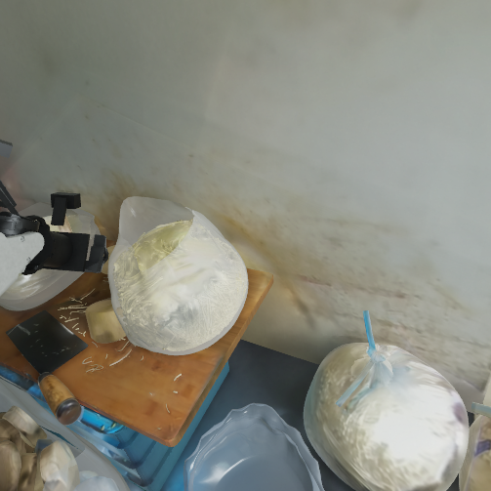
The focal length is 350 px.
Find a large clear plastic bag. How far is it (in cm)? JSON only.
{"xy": [205, 311], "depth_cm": 49.7}
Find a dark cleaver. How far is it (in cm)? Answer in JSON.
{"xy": [37, 342], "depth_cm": 62.0}
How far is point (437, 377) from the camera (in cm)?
55.8
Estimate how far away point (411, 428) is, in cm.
50.4
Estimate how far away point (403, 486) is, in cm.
49.0
